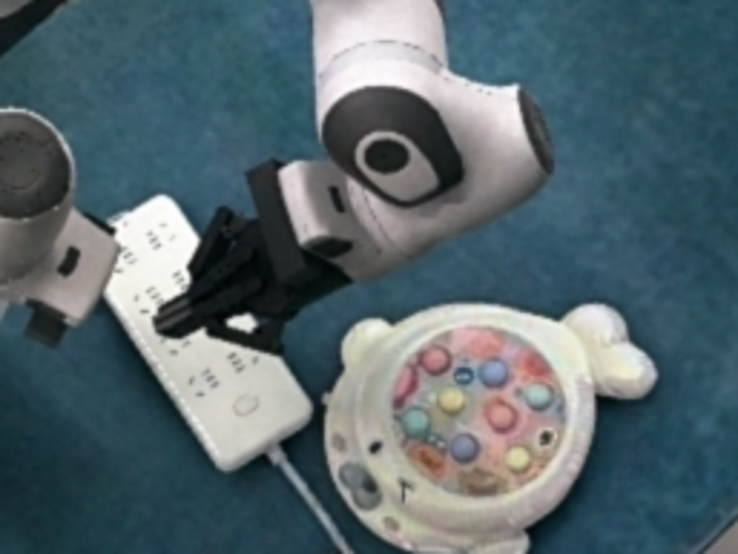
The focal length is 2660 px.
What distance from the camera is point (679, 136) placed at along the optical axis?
231.9 cm

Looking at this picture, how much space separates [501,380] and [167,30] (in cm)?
43.4

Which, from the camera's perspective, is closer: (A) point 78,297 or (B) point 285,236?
(A) point 78,297

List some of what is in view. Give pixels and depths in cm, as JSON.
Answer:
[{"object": "white animal-shaped toy", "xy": [406, 457], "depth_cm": 216.7}]

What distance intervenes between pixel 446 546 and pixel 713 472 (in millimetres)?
236

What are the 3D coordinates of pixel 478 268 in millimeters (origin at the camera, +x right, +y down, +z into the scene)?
(93, -7, 2269)

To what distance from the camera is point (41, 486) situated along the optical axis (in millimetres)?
2186

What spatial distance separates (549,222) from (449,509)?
282 mm

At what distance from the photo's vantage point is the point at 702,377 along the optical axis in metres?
2.252

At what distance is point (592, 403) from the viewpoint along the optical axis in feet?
7.221

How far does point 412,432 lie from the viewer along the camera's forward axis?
2170mm

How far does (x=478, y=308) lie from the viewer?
2.232 metres

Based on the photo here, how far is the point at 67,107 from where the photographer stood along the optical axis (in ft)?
7.515

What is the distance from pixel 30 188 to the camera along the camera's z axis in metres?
1.629

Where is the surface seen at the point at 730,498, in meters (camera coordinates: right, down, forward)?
(0.298, 0.182, 2.221)

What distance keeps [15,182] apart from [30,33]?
709 millimetres

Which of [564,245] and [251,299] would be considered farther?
[564,245]

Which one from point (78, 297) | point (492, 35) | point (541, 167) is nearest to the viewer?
point (78, 297)
